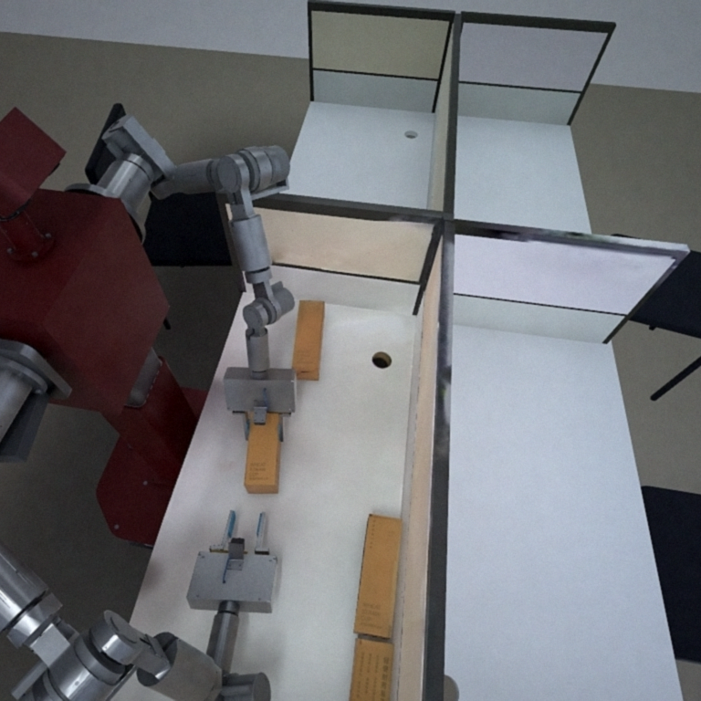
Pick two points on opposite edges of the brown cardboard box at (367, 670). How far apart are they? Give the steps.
Physical span ≈ 6.7 cm
Edges: (352, 669), (391, 673)
Apparent span = √((391 - 352)² + (673 - 669)²) = 39 px
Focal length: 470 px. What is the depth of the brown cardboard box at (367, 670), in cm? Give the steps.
Distance = focal length · physical span / apparent span = 470 · 6.7 / 39 = 80.7 cm
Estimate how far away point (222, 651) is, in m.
0.73
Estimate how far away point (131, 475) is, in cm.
146.6
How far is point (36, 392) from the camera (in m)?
0.70
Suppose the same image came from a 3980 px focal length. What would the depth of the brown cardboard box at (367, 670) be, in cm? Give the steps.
Distance = focal length · physical span / apparent span = 3980 · 6.7 / 39 = 683.7 cm
